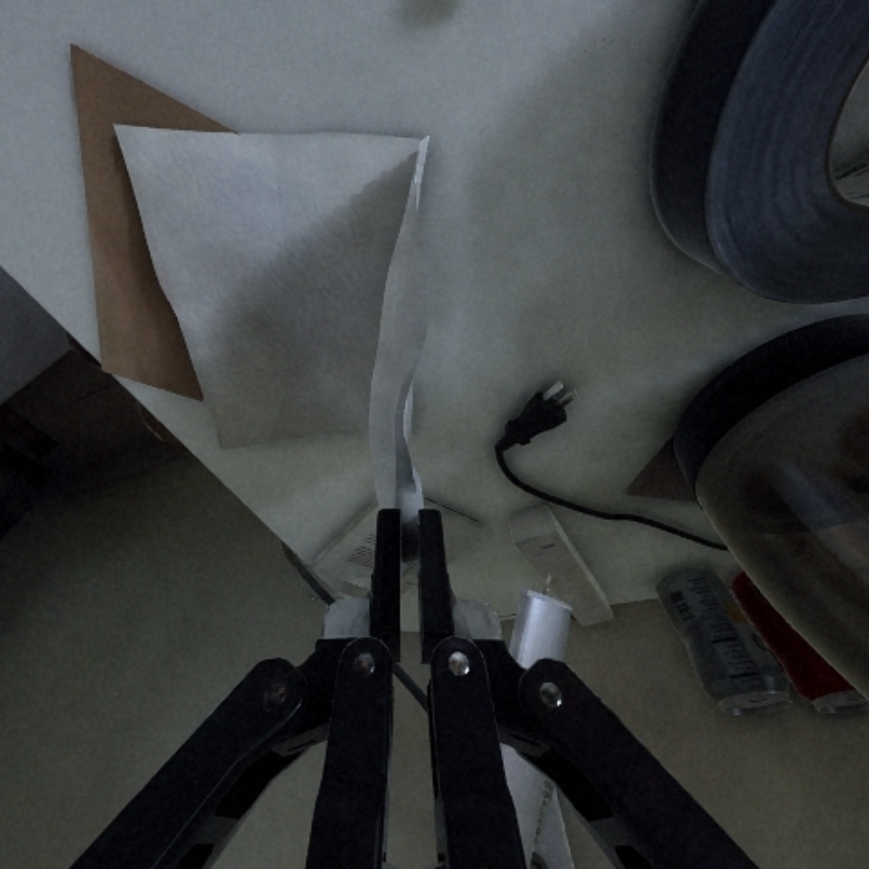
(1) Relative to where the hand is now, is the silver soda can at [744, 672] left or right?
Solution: Right
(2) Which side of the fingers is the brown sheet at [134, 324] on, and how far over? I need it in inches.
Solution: Left: 6.4 inches
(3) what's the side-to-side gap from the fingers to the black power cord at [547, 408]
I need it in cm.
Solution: Right: 9.3 centimeters
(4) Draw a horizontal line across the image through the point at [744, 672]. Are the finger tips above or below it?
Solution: Above
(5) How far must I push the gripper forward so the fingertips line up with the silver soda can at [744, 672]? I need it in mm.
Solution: 39 millimeters
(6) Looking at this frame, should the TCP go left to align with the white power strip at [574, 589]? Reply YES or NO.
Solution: NO
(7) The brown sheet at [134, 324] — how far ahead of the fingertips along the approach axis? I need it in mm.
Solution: 144 millimeters
